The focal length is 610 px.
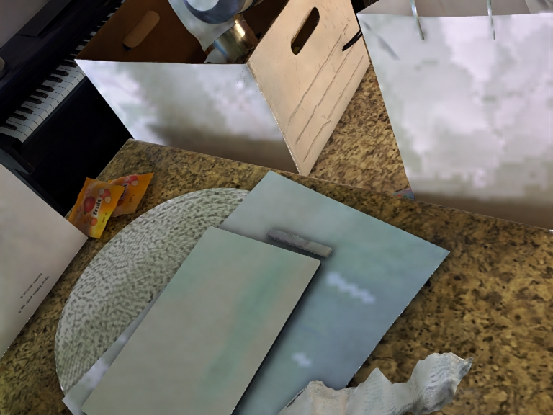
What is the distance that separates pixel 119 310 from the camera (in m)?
0.864

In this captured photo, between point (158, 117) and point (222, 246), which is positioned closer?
point (222, 246)

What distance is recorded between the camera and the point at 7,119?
6.203 feet

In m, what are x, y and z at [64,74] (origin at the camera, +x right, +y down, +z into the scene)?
(-0.668, -0.418, 1.917)

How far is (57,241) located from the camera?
0.946 metres

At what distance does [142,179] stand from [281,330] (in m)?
0.406

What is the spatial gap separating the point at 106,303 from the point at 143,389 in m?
0.177

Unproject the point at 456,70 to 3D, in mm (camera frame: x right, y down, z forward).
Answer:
(184, -140, 624)

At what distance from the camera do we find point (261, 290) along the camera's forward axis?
30.53 inches

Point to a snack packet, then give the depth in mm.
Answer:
[134, 185], 1001 mm

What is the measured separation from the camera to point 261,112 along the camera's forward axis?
953 millimetres

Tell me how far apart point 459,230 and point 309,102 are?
1.280 ft

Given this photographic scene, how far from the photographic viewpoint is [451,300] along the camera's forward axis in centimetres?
69.1

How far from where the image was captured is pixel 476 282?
2.272 feet

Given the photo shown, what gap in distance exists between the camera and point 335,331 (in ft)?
2.333

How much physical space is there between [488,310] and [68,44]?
1.737 m

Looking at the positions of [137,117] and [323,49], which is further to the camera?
[137,117]

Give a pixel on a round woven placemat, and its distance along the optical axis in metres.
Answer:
[91,306], 0.889 metres

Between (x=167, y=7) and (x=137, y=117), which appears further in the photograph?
(x=167, y=7)
